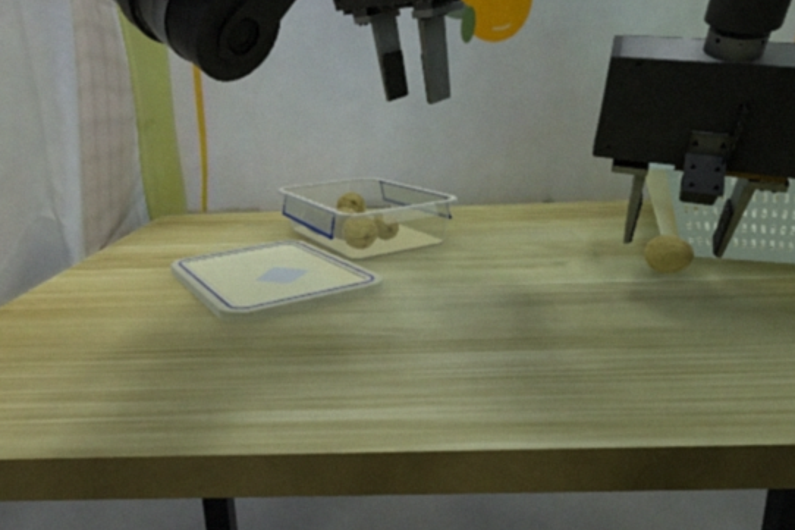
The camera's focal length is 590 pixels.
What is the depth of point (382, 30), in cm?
56.0
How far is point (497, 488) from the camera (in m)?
0.30
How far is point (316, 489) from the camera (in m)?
0.30
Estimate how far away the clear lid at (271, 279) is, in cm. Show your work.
True span ≈ 15.3 cm
Opposite edges: (193, 293), (356, 264)
Span in pixels = √((356 − 193)² + (293 − 264)²) = 166 px
Distance from the camera = focal length × true span / span in pixels = 590 × 15.3 / 166 = 54.4 cm
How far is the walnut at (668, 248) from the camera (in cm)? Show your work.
True span ≈ 3.5 cm
Opposite edges: (668, 234), (668, 274)
Span in pixels = 274 − 234 = 40 px
Distance from the camera = focal length × true span / span in pixels = 590 × 3.5 / 40 = 51.6 cm
